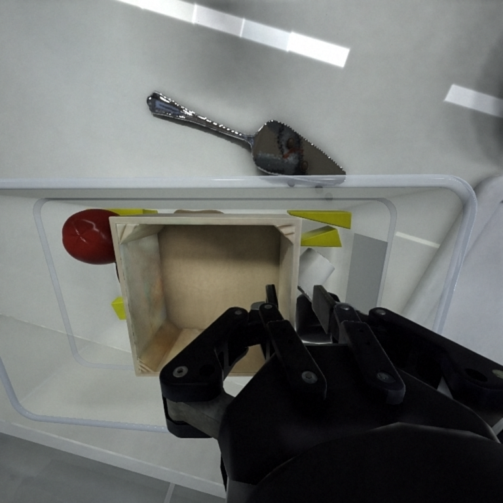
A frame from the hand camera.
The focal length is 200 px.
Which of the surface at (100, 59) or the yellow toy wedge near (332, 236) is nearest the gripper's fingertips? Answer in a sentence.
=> Between the surface at (100, 59) and the yellow toy wedge near (332, 236), my fingertips are closest to the yellow toy wedge near (332, 236).
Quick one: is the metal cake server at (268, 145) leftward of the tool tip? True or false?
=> True.
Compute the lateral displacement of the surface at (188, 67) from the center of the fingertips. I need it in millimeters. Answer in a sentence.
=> Measured sideways from the fingers, the position of the surface at (188, 67) is 100 millimeters left.
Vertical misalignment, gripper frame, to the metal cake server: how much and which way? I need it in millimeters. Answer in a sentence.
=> The end-effector-frame vertical offset from the gripper line to the metal cake server comes out to 134 millimeters up.
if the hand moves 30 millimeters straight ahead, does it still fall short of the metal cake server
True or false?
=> True.
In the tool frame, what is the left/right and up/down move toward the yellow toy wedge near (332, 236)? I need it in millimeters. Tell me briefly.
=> Move the gripper 44 millimeters right and 45 millimeters up.
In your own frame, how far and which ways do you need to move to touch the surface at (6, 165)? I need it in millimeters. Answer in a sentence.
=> The three-part move needed to put the fingertips on the surface at (6, 165) is 334 millimeters left, 122 millimeters up and 91 millimeters forward.
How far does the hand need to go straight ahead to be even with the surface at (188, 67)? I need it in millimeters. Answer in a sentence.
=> For the fingertips to be even with the surface at (188, 67), the arm must advance 77 millimeters.
